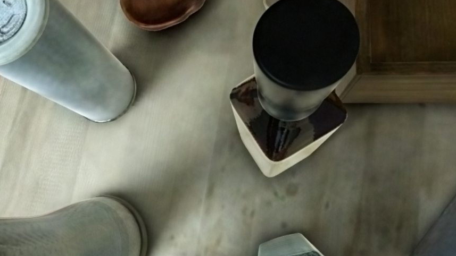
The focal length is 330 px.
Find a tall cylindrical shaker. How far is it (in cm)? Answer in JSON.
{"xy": [56, 50], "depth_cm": 16.1}
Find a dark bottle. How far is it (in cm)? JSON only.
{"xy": [282, 141], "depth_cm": 12.9}
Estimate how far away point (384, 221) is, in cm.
20.8
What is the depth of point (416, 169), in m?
0.210
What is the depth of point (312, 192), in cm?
21.9
